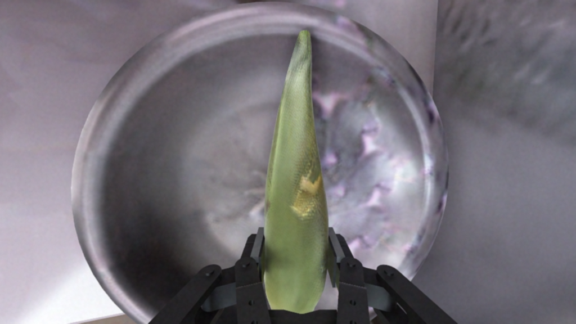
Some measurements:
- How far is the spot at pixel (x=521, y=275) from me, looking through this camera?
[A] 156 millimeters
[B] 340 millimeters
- A
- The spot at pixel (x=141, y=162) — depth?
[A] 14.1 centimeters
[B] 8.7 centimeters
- A
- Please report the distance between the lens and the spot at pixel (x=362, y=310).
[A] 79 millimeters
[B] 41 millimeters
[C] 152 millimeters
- A
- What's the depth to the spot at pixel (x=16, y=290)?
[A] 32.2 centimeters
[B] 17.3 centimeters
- B
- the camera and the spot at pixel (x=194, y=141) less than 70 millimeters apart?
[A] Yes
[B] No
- B
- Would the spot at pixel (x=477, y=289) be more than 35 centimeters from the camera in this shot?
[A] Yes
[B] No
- B
